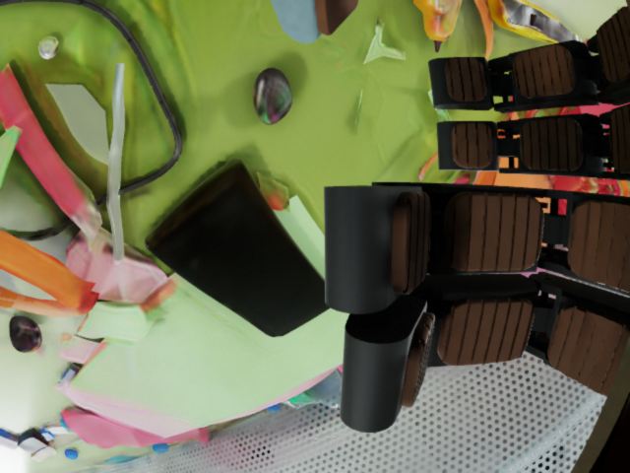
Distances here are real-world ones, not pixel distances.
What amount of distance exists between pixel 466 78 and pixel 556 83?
0.035 m

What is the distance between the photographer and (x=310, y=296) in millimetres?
262

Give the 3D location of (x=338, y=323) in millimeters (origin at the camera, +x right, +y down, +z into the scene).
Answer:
(23, 88, 301)

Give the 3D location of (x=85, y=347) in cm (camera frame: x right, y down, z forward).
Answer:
(-21.5, 10.3, 21.6)

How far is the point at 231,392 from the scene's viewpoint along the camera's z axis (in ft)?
1.019

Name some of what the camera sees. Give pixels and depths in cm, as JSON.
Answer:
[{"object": "folded orange paper", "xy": [78, 295], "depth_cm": 14.7}, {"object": "black phone", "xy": [212, 235], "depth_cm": 19.0}, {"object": "red paper strip", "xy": [34, 150], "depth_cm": 11.3}, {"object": "dark brown ovoid", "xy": [273, 91], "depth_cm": 14.1}, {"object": "green paper scrap", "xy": [387, 50], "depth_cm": 16.0}, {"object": "pale flat scrap", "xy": [79, 108], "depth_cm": 11.8}]

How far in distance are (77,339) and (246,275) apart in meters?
0.180

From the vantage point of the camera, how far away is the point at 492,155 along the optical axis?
0.099 metres

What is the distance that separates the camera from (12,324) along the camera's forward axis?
16.2 centimetres

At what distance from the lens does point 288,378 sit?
32.9cm

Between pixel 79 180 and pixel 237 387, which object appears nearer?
pixel 79 180

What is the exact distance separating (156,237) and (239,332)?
129 mm

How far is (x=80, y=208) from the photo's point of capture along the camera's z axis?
0.472 feet

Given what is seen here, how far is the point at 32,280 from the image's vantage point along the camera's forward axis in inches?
4.64

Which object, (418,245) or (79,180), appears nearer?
(418,245)

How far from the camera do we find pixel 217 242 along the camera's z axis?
0.639ft

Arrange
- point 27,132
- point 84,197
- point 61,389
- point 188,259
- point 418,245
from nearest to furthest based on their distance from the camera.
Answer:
point 418,245 → point 27,132 → point 84,197 → point 188,259 → point 61,389

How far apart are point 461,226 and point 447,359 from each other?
3.2 cm
